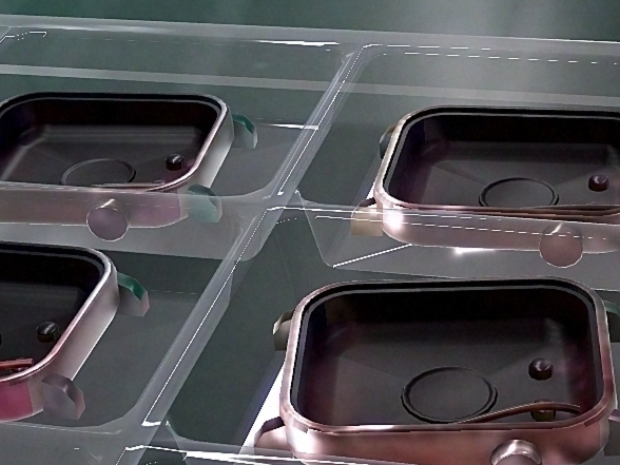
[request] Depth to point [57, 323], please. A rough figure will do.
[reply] 26 cm
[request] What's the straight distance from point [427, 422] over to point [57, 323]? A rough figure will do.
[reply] 6 cm
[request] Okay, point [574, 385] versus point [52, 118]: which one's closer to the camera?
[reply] point [574, 385]
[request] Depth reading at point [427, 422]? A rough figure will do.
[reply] 23 cm
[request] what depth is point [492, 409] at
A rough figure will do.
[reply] 23 cm
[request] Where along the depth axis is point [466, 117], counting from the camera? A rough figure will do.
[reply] 29 cm
